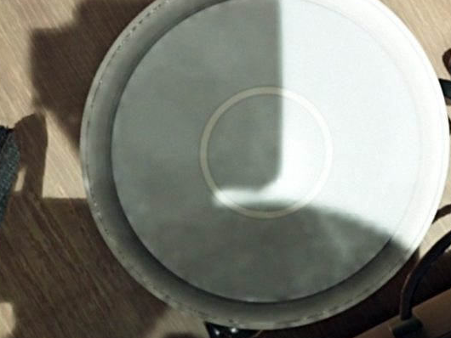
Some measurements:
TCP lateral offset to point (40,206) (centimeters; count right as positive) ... -5.8
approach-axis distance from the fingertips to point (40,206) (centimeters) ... 2.2
